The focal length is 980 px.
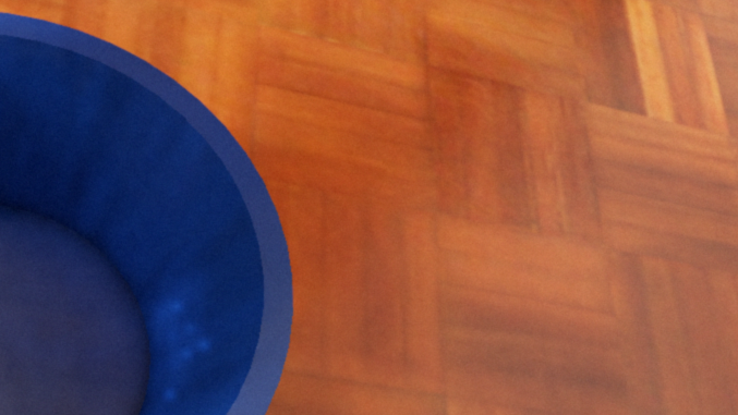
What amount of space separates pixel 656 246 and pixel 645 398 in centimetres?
12.0

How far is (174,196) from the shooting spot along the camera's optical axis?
49.4cm

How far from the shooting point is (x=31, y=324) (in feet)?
1.627

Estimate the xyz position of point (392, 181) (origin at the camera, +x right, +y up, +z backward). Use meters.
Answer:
(0.015, 0.017, -0.644)

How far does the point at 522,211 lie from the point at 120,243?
280 millimetres

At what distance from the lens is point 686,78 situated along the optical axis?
80.9 centimetres

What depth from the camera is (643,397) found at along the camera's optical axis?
0.628 m

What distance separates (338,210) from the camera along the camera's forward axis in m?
0.616

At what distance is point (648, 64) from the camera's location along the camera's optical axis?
80.1 centimetres

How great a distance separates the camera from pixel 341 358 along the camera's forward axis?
1.841 feet

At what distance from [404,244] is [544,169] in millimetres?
136

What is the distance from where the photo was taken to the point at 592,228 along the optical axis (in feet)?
2.256

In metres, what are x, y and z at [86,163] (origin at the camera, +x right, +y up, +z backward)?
(-0.149, 0.023, -0.508)

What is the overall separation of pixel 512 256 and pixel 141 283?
251 millimetres

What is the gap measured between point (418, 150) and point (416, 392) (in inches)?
6.90

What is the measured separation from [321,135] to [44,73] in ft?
0.689

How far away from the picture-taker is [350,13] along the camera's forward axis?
0.711 meters

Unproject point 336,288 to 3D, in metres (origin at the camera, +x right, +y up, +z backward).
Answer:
(-0.020, -0.048, -0.585)
